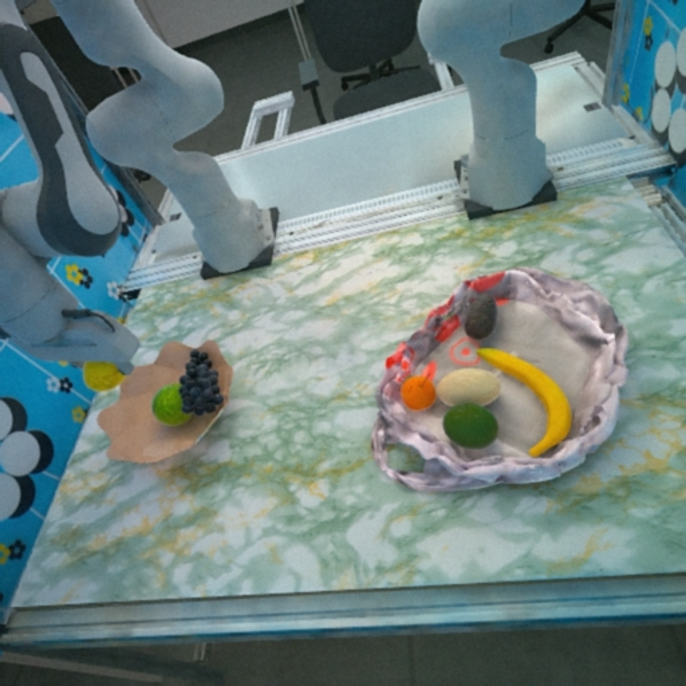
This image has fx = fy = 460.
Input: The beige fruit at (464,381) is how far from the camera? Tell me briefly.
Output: Depth: 64.5 cm.
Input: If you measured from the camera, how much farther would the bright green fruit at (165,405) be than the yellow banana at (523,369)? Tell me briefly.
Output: Roughly 10.2 cm farther from the camera.
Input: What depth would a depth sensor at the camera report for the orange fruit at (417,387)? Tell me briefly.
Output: It's 67.5 cm away.
